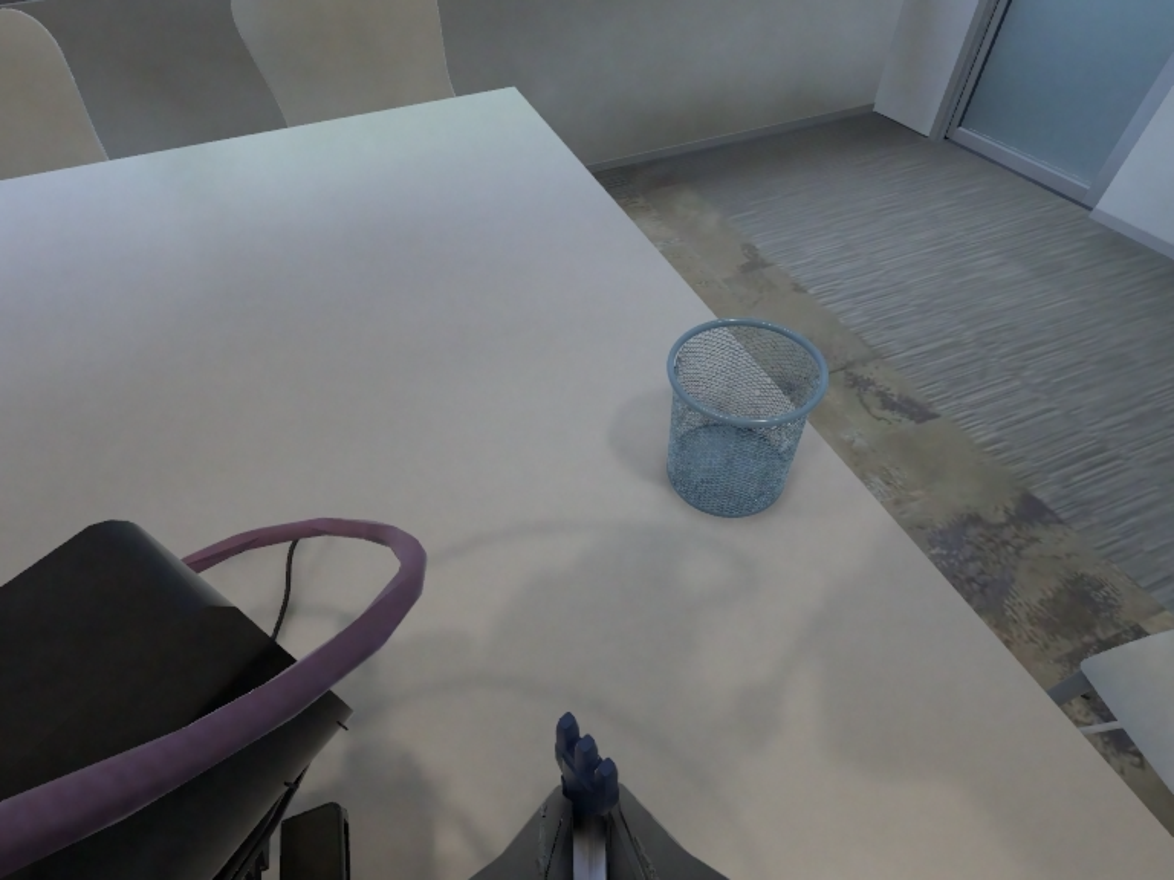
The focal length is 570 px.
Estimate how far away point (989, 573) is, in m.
1.449
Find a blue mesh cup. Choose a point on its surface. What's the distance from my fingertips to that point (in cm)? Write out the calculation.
Where the fingertips would meet: pixel (587, 775), depth ≈ 9.5 cm
Blue mesh cup: pixel (705, 469), depth ≈ 39.4 cm
Forward = object depth - fingertip depth = 39.4 - 9.5 = 29.9 cm
Right of the fingertips ≈ 8.2 cm
Down from the fingertips ≈ -3.5 cm
Total distance = sqrt(forward^2 + right^2 + down^2) = sqrt(29.9^2 + 8.2^2 + (-3.5)^2) = 31.2 cm
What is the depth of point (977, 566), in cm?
146.4
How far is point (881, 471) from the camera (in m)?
1.676
